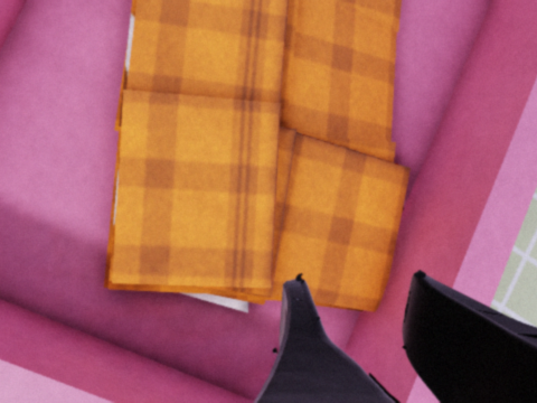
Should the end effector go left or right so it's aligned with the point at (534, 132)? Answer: Right, no doubt.
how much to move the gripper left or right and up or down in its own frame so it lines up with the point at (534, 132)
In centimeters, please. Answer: Aligning the claw with the point at (534, 132) in the end effector's frame takes 11.3 centimeters to the right and 3.2 centimeters up.
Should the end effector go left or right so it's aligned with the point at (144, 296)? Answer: Left, no doubt.
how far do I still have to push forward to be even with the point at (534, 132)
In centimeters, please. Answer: Looks like 9.0 centimeters.
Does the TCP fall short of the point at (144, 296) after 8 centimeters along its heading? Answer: Yes
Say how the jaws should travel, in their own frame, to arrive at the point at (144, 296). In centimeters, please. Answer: It's 7.9 centimeters to the left, 5.7 centimeters down and 9.6 centimeters forward in the gripper's frame.
